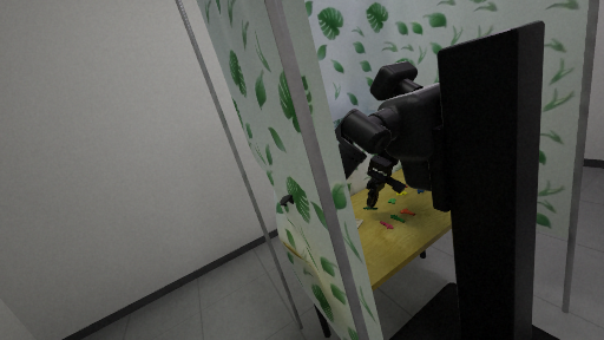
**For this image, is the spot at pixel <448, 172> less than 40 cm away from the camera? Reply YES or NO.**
NO

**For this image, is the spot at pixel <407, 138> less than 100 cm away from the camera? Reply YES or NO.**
YES

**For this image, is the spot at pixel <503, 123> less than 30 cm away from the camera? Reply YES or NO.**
NO

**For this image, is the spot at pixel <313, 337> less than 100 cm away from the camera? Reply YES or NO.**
NO

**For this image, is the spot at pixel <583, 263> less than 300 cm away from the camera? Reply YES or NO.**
YES

